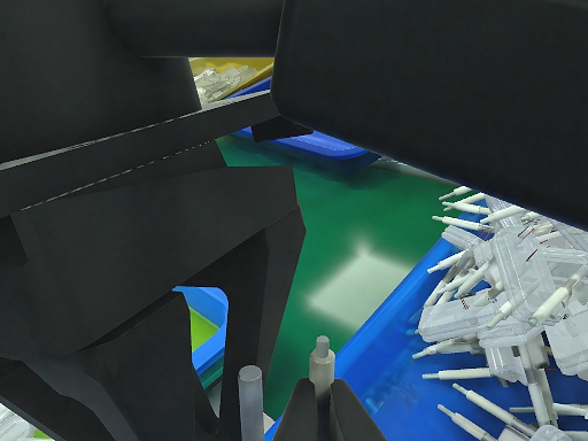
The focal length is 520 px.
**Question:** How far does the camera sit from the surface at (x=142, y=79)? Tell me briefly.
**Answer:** The surface at (x=142, y=79) is at a depth of 9.3 cm.

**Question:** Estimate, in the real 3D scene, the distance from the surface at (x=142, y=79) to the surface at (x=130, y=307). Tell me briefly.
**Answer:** Measured in 3D, the distance from the surface at (x=142, y=79) to the surface at (x=130, y=307) is 4.1 cm.

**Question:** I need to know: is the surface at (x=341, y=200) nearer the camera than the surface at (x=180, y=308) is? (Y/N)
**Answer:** N

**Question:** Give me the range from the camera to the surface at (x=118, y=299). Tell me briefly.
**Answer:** Looking through the camera, the surface at (x=118, y=299) is about 8.1 cm away.

